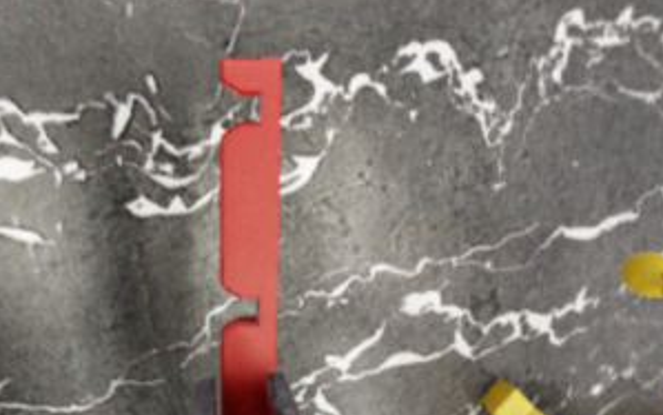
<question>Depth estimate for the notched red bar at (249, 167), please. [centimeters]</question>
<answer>Its depth is about 10.7 centimeters.</answer>
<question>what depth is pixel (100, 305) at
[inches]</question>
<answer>I'd estimate 5.9 inches.</answer>
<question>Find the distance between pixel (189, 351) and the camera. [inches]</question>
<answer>The camera is 6.6 inches from pixel (189, 351).</answer>
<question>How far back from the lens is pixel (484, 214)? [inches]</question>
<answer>Its depth is about 9.0 inches.</answer>
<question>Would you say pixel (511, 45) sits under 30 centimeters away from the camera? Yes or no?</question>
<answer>yes</answer>
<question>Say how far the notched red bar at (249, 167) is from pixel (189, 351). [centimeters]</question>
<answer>10.1 centimeters or so.</answer>
